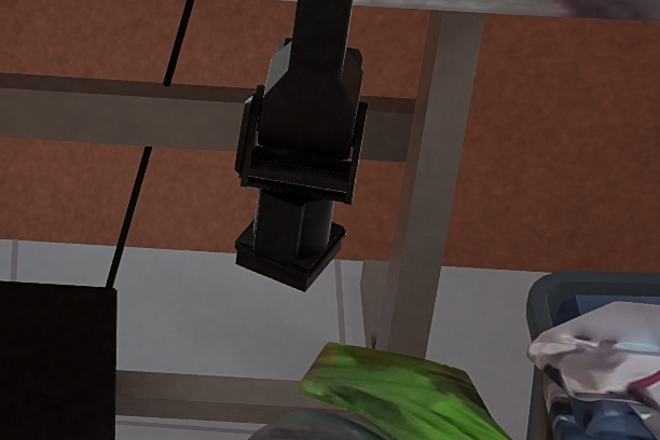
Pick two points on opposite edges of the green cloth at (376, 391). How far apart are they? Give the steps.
Actual size ≈ 17.7 cm
Edges: (303, 377), (490, 415)
Size in the image = √((490 - 303)² + (415 - 377)²) = 191 px
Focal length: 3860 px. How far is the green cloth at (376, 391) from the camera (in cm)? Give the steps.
Depth = focal length · actual size / size in the image = 3860 · 17.7 / 191 = 357.7 cm
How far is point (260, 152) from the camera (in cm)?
286.9
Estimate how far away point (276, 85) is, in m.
2.81
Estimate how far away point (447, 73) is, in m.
3.65
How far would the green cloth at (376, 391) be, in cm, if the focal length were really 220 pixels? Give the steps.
Depth = focal length · actual size / size in the image = 220 · 17.7 / 191 = 20.4 cm
